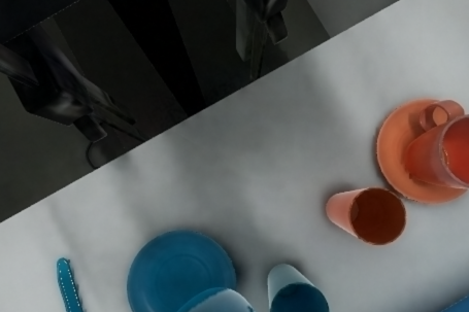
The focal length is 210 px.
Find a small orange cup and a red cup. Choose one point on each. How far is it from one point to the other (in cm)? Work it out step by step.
Small orange cup: pixel (364, 208), depth ~ 19.2 cm
Red cup: pixel (459, 138), depth ~ 18.8 cm
Difference in the image plane ~ 10.4 cm
Depth difference = 19.2 - 18.8 = 0.4 cm
Total distance = sqrt(difference in the image plane**2 + depth difference**2) = sqrt(10.4**2 + 0.4**2) = 10.4 cm
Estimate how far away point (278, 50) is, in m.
0.896
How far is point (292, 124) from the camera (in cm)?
20.9
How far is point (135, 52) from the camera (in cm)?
69.1
